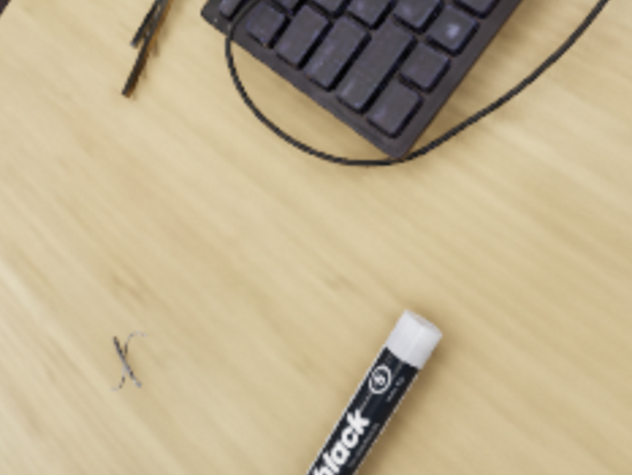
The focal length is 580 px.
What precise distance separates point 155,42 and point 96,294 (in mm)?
143

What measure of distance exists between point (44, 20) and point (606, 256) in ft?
1.128

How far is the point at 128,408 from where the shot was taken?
0.306 m

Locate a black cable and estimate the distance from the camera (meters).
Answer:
[229, 58], 0.256 meters

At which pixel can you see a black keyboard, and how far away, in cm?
(391, 71), 24.6 cm

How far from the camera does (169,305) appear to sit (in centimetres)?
30.3

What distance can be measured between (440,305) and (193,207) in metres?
0.136

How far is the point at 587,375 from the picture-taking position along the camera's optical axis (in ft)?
0.729

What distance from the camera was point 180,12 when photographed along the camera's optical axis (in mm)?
321

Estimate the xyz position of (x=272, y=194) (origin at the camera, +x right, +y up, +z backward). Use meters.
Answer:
(-0.020, 0.022, -0.286)

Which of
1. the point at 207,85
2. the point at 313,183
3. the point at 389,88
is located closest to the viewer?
the point at 389,88

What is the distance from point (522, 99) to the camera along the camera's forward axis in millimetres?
242

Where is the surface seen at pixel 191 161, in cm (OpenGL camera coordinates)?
(-6.4, 4.1, -30.7)

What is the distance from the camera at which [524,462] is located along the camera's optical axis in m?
0.228

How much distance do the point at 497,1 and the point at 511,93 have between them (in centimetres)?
3.9

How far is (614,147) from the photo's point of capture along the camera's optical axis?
8.87 inches

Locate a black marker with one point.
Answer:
(405, 343)

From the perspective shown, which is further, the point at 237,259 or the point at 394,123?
the point at 237,259

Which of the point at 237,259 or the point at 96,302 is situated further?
the point at 96,302

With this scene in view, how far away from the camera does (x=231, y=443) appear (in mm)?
281
